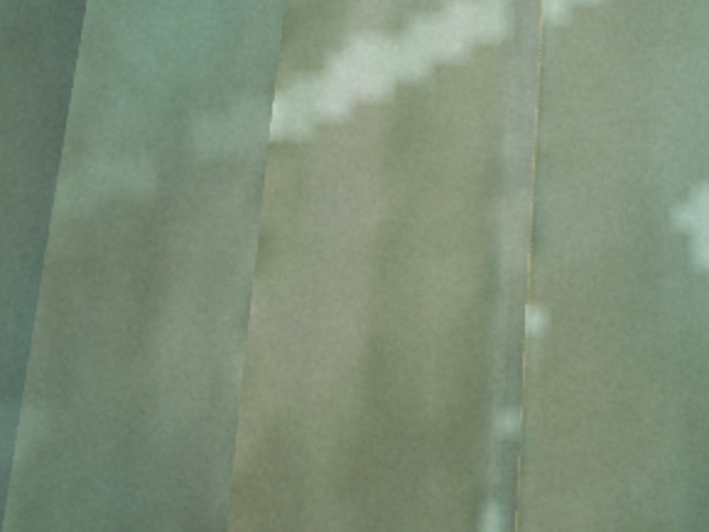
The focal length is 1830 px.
**What's the camera depth reading for point (398,30), in m? Number only.**
0.136

**Can you see whether point (459,283) or point (116,427) is farther from the camera?**
point (116,427)

**I want to know how far point (236,214) is from the camera. In m, please. Number only.**
0.143

**How far away does point (695,246) sit from the point where this was shot, in m? Number only.**
0.109

**In this picture, how far from the camera is point (310,408), in m? Number only.**
0.130

**How much distance separates the camera from point (469,491), in m? Number only.**
0.117

**Distance, point (116,427) to point (398,30), in m? Number only.**
0.039

